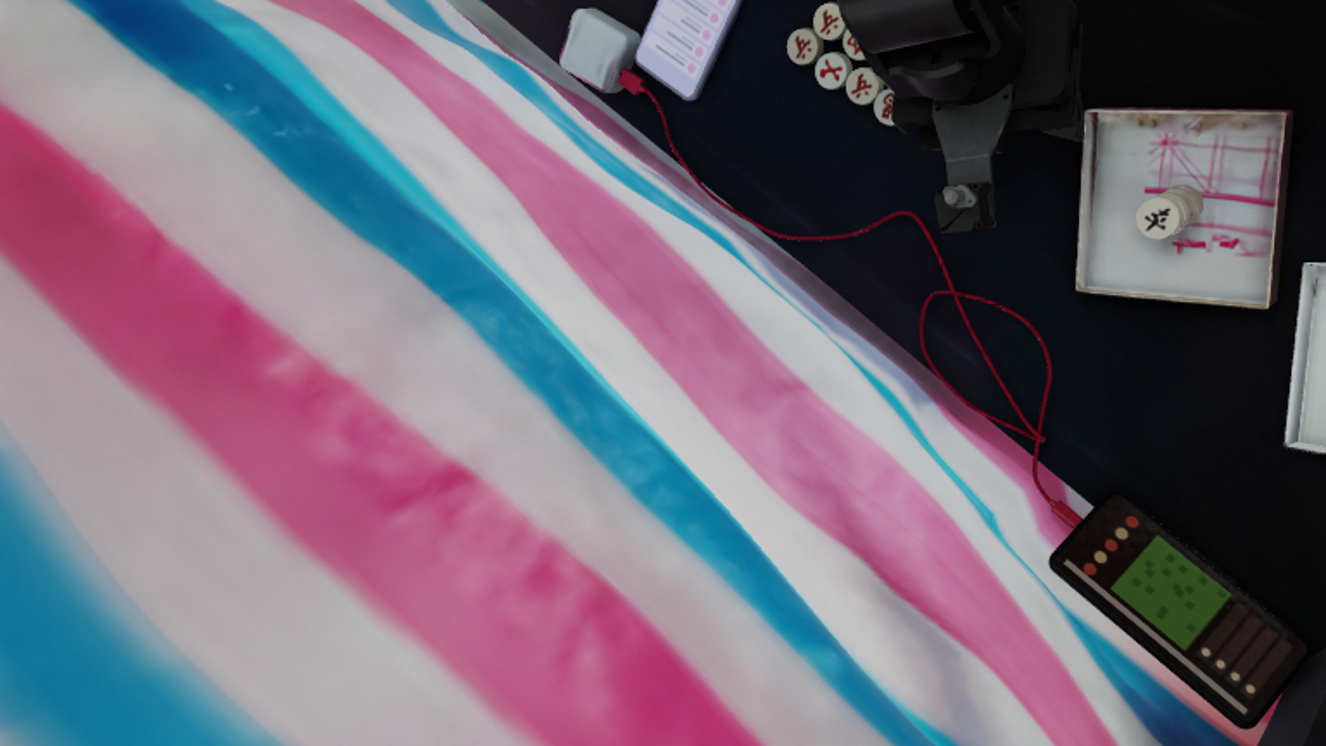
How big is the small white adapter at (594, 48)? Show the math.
Physical size ≈ 6.2 cm
Edges: (566, 36), (633, 65)
Apparent size = √((633 − 566)² + (65 − 36)²) = 73 px
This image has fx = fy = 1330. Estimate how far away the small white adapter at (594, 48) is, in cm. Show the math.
Distance = focal length × physical size ÷ apparent size = 1330 × 6.2 ÷ 73 = 113.0 cm
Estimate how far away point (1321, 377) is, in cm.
84.3
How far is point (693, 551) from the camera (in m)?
0.672
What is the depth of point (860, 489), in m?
0.795
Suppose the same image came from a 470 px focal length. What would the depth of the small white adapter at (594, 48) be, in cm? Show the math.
Distance = focal length × physical size ÷ apparent size = 470 × 6.2 ÷ 73 = 39.9 cm
